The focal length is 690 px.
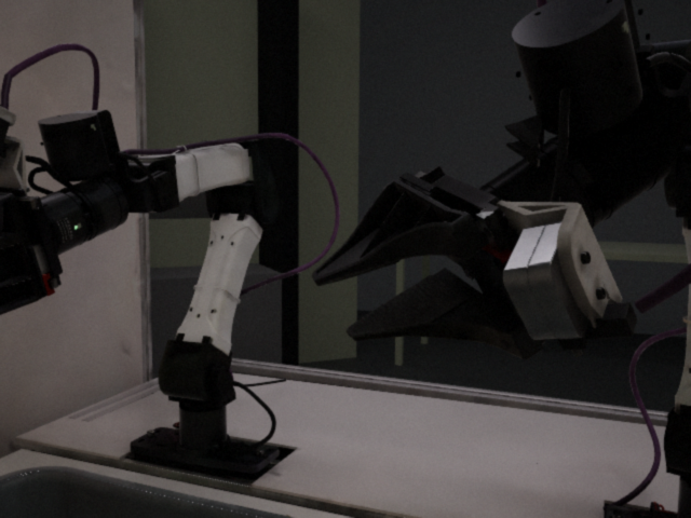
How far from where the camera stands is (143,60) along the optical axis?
1246 mm

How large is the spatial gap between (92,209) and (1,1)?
0.475 m

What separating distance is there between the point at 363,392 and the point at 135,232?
0.502 m

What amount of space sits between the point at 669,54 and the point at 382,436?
0.757 metres

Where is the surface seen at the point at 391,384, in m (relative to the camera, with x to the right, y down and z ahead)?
(0.085, 0.233, 1.285)

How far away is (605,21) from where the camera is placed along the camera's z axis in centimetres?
33.7

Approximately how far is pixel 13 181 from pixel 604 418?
95.3 centimetres

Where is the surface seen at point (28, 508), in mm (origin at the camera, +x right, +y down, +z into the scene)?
(-256, 202, 559)

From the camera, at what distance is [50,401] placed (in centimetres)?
108.6

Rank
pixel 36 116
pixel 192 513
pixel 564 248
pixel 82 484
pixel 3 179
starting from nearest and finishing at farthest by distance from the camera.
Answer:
1. pixel 564 248
2. pixel 192 513
3. pixel 82 484
4. pixel 3 179
5. pixel 36 116

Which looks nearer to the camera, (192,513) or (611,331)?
(611,331)

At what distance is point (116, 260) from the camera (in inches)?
47.56

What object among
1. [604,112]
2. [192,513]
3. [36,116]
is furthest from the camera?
[36,116]

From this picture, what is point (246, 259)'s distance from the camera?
98.2 cm

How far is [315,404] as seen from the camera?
1174 mm

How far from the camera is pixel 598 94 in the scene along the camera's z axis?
1.164ft

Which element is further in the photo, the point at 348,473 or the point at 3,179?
the point at 348,473

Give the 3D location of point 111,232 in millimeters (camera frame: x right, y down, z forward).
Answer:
(-403, -46, 1194)

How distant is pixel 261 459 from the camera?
0.898 meters

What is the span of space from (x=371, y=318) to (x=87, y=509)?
296 millimetres

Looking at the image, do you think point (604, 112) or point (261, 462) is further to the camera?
point (261, 462)

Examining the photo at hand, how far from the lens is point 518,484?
0.869m

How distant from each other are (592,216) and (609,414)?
0.855m
